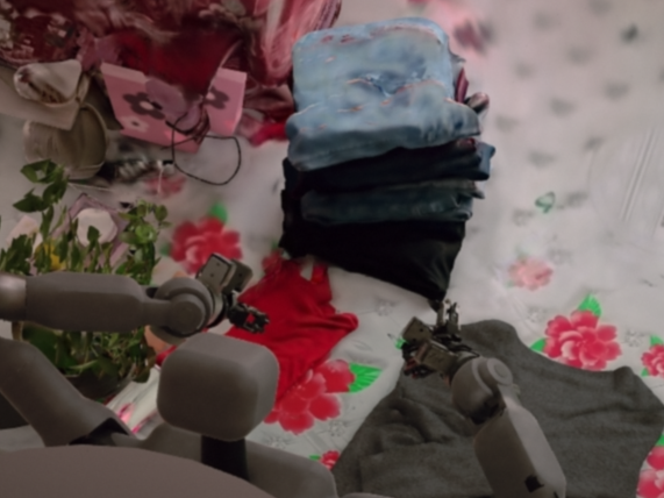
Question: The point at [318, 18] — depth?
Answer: 15.3 ft.

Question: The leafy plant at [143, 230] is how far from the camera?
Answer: Maybe 14.1 ft.

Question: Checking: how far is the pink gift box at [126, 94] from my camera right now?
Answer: It's roughly 15.3 ft from the lens.

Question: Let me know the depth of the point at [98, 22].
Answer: 15.3 ft, roughly.

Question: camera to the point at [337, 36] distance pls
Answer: 14.6 ft, roughly.

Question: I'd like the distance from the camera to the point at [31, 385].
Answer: Roughly 12.8 ft.

